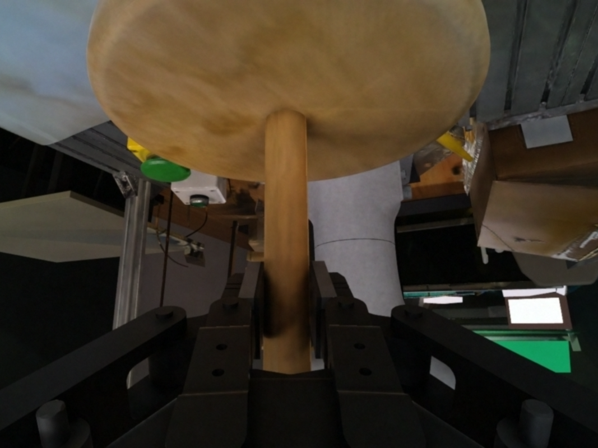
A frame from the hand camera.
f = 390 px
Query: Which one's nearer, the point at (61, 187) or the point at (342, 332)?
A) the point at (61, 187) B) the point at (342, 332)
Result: B)
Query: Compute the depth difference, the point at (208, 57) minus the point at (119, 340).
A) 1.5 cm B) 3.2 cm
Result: B)
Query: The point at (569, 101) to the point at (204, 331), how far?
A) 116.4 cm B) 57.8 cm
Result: B)
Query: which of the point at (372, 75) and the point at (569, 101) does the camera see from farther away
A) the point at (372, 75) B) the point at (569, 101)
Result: B)
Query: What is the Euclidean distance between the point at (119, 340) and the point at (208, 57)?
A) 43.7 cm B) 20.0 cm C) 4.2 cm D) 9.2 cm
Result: D)
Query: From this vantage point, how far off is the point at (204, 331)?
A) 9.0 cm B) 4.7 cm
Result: A)
